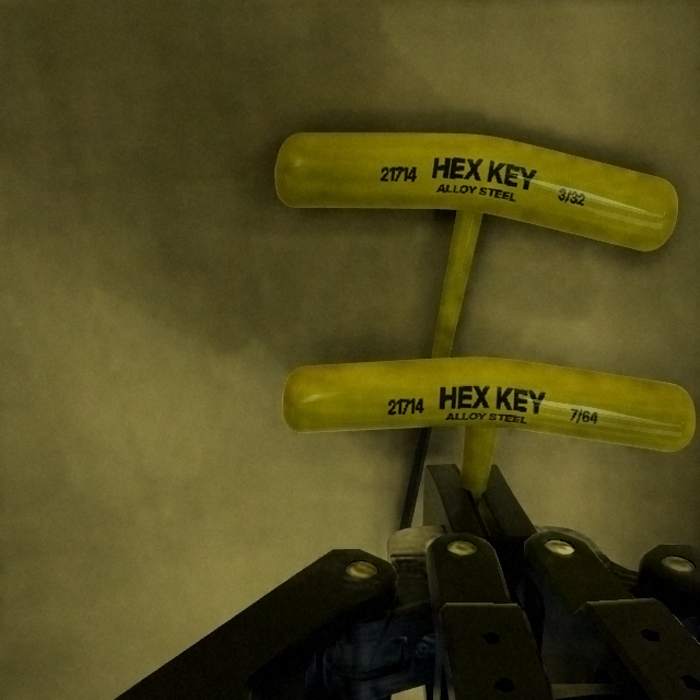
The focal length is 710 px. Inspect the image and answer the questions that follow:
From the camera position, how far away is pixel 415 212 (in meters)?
0.15

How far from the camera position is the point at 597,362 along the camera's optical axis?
168 millimetres

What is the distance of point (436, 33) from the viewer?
0.446ft

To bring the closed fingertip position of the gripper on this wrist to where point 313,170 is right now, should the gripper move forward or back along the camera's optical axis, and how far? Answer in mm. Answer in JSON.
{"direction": "back", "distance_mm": 33}

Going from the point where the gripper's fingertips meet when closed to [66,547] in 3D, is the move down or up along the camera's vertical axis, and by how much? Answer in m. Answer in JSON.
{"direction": "down", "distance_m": 0.022}

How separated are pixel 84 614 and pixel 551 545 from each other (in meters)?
0.16

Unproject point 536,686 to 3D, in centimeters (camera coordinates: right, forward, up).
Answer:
(2.2, 8.3, -3.9)

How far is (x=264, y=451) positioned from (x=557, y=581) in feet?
0.31

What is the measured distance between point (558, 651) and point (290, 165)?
0.10 m

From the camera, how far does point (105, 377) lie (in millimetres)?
179

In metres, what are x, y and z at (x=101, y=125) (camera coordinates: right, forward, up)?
(-0.052, 0.149, 0.047)

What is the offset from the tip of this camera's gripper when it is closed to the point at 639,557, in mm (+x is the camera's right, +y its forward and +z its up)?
(54, 27, -21)

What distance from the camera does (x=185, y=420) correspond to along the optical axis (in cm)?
18.4

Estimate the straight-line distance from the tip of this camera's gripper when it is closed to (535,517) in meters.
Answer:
0.04

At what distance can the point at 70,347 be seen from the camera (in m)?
0.17

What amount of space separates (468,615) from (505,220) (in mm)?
87

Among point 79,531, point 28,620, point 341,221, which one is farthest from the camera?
point 28,620

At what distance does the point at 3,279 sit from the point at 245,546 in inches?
3.80

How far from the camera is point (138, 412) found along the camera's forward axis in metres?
0.18

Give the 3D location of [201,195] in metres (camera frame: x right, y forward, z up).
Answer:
(-0.032, 0.154, 0.034)

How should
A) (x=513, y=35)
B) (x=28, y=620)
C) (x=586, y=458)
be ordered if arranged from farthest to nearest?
(x=28, y=620)
(x=586, y=458)
(x=513, y=35)

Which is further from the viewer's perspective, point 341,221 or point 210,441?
point 210,441

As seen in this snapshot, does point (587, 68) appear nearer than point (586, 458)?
Yes

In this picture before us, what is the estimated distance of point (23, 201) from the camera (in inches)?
6.21

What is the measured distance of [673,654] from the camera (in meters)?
0.09

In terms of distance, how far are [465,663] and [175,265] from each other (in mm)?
109

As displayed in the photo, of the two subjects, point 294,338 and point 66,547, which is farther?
point 66,547
